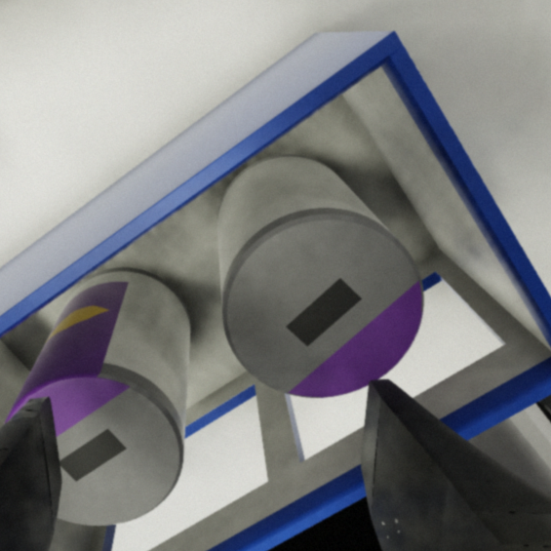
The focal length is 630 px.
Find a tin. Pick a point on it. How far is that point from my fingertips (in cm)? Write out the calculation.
Where the fingertips would meet: pixel (209, 431), depth: about 12.0 cm
Tin: pixel (283, 245), depth: about 13.3 cm
Ahead = object depth - fingertip depth = 13.3 - 12.0 = 1.3 cm
Right of the fingertips: about 1.6 cm
Down from the fingertips: about -3.6 cm
Distance = sqrt(ahead^2 + right^2 + down^2) = sqrt(1.3^2 + 1.6^2 + (-3.6)^2) = 4.1 cm
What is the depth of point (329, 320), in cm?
13.8
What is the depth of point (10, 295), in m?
0.146
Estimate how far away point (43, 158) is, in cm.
20.6
